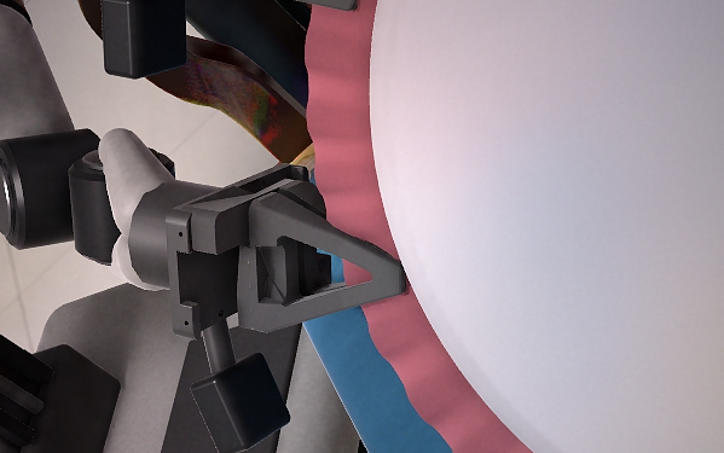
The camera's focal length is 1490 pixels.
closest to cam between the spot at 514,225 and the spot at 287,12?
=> the spot at 514,225
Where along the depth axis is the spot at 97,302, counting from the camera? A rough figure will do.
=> 166 centimetres
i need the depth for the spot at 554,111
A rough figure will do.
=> 61 centimetres
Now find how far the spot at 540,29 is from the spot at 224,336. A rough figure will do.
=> 26 centimetres
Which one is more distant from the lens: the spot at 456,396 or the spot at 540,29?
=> the spot at 456,396
